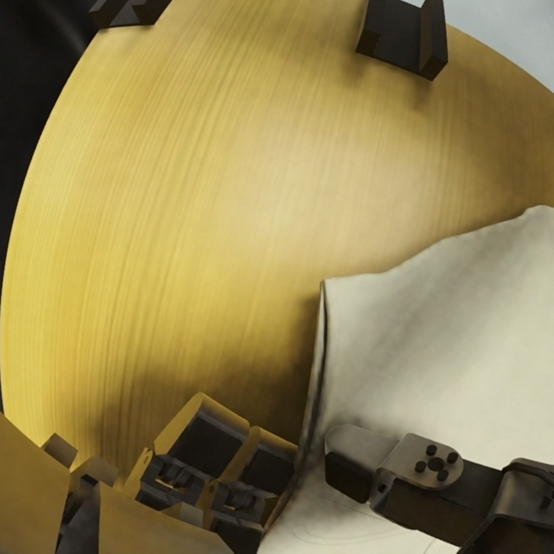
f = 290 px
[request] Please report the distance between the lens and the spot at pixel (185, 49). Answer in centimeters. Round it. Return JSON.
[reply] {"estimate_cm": 12}
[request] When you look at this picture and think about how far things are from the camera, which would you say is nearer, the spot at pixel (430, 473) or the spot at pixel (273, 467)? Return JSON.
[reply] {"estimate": "spot at pixel (430, 473)"}
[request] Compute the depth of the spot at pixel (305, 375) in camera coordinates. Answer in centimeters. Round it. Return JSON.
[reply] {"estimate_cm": 13}
